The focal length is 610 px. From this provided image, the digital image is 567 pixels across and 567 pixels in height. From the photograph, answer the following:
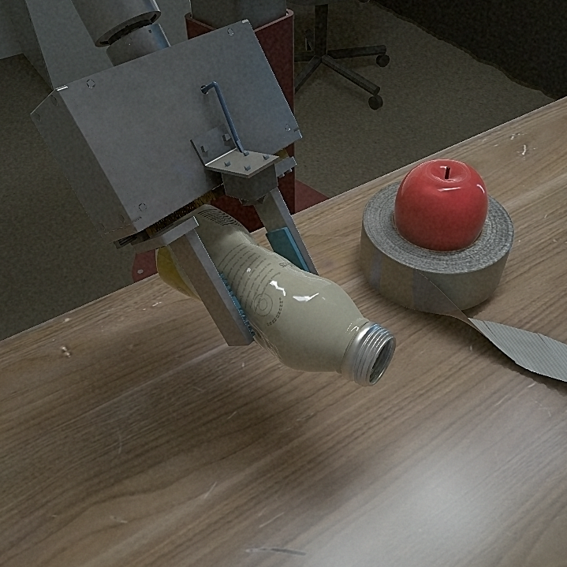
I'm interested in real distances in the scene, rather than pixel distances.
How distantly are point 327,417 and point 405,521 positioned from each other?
92 millimetres

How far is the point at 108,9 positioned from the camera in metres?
0.333

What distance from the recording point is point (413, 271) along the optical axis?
0.495 meters

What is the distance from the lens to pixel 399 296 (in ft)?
1.714

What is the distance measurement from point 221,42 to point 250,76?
0.027 m

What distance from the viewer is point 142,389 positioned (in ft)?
1.560

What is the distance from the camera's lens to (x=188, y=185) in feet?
1.135

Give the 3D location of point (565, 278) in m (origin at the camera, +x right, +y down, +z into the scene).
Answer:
(0.255, -0.004, 0.549)

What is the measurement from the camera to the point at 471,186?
48.6 centimetres

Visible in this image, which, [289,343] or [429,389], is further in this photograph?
[429,389]

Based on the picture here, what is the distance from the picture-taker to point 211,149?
356 mm

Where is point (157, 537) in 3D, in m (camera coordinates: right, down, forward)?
(-0.082, 0.165, 0.395)

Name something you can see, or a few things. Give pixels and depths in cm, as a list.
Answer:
- grey duct tape roll (477, 266): 49.2 cm

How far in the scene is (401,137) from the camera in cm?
227.0

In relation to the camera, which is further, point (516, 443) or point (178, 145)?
point (516, 443)

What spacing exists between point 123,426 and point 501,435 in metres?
0.279

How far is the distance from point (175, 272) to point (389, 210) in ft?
0.736

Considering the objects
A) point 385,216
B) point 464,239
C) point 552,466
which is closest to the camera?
point 552,466
